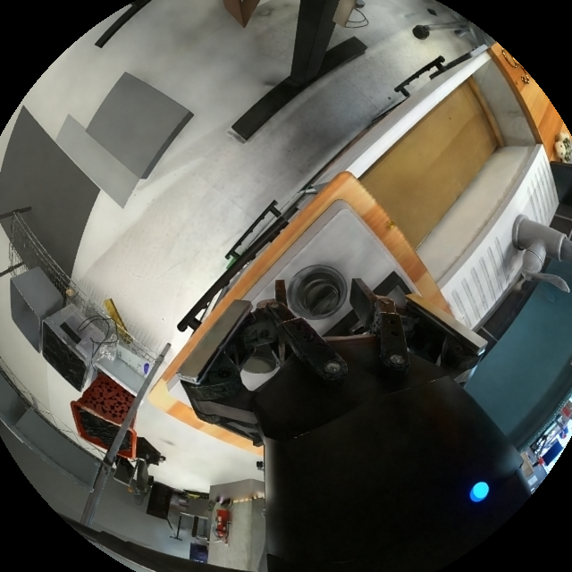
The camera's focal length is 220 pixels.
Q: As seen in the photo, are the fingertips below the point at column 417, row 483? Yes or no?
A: No.
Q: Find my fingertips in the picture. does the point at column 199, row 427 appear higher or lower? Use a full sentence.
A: The point at column 199, row 427 is lower in the picture.
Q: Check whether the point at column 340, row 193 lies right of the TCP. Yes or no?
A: Yes.
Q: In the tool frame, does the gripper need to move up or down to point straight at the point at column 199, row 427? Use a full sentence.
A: To aim directly at the point at column 199, row 427, the end effector must shift, in its own frame, down.
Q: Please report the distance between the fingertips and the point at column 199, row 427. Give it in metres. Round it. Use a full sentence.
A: The point at column 199, row 427 lies roughly 0.30 m from the fingertips.
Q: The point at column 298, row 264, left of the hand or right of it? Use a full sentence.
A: In the photo, the point at column 298, row 264 is found to the left of the gripper.
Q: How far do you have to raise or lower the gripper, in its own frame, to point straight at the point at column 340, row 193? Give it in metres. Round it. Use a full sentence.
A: The up/down move of the end effector in its own frame that lines it up with the point at column 340, row 193 is 0.07 m up.
